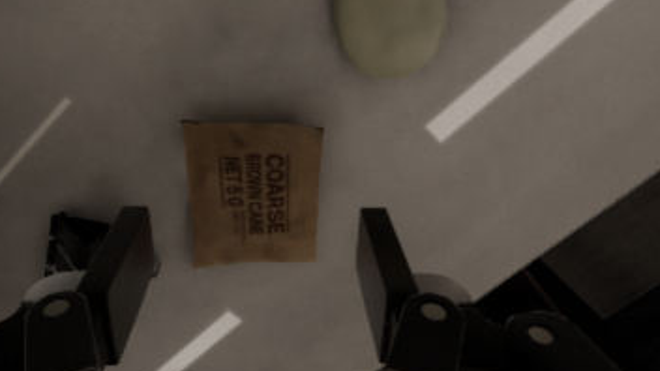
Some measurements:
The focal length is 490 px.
Is the plastic spoon @ (x=409, y=23) left or right of the gripper, and by how much, in cm? Right: 4.7 centimetres
Is the brown paper packet @ (x=252, y=205) left or right of the gripper, and by how much, in cm? Left: 0.2 centimetres
fingertips to the plastic spoon @ (x=409, y=23), forward component along the gripper's pointing direction only, in cm? 2.4 centimetres
What is the remaining forward travel for the fingers to reach the brown paper packet @ (x=252, y=205), in cm? 2.8 centimetres
